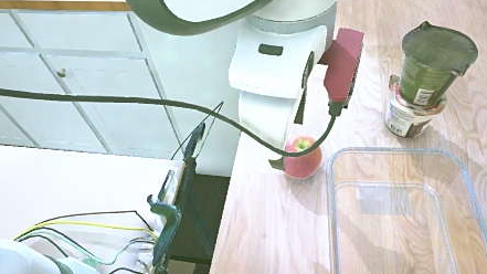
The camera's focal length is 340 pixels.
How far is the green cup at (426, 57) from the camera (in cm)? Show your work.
True span ≈ 9.6 cm
Edges: (404, 35), (452, 83)
Apparent span = √((452 − 404)² + (83 − 35)²) = 68 px
Distance = focal length × true span ÷ apparent span = 340 × 9.6 ÷ 68 = 48.0 cm
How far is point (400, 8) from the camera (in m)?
0.81
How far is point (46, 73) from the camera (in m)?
1.24
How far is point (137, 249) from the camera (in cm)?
65.3
